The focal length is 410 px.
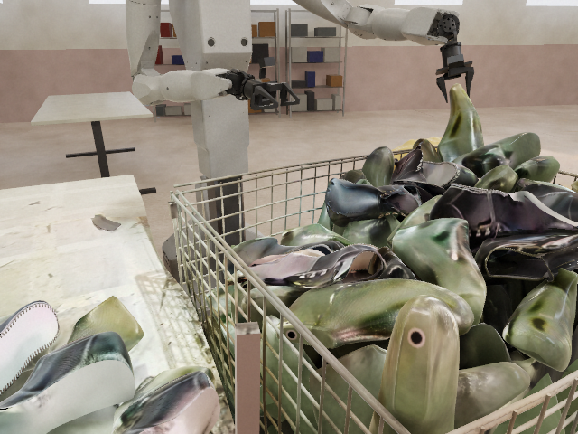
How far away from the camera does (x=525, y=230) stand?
2.487ft

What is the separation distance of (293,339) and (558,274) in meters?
0.441

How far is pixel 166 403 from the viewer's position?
573 millimetres

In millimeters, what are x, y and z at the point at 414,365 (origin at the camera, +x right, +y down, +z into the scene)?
(117, 139, 387)

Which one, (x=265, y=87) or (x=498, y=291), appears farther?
(x=265, y=87)

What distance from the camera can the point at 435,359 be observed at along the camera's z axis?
0.401 m

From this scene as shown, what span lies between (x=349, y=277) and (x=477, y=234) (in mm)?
273

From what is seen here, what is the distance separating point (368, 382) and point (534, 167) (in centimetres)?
82.8

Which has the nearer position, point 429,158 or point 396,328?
point 396,328

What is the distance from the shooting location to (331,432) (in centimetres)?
54.1

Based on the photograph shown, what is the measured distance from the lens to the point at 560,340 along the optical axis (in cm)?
55.5

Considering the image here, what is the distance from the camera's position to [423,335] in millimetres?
389

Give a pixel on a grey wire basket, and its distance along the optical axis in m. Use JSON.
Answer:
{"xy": [397, 426], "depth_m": 0.388}

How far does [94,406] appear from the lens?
0.657 metres

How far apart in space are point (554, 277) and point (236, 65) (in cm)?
121.2

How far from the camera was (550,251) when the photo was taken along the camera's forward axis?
651mm

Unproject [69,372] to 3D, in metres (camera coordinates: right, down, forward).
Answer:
(-0.337, 0.239, 0.634)

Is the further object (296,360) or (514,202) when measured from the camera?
(514,202)
